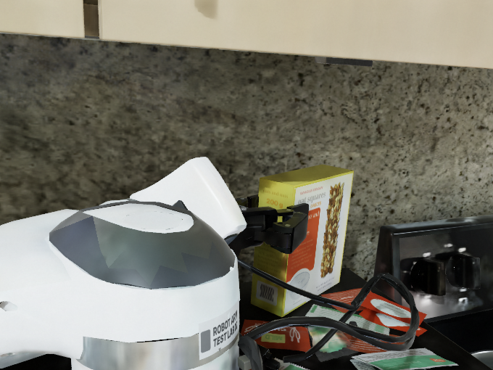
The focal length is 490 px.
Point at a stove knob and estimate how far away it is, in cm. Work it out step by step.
Location: (467, 270)
Edges: (463, 253), (463, 288)
Apparent span = 288 − 253 = 35 px
Real span ≈ 5.2 cm
Distance from the camera = focal length × real span / apparent span = 490 × 5.2 / 35 = 72.8 cm
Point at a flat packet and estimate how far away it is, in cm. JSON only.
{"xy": [415, 358], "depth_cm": 49.2}
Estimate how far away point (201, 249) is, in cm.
26.0
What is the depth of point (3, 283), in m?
0.256
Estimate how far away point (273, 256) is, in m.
0.554
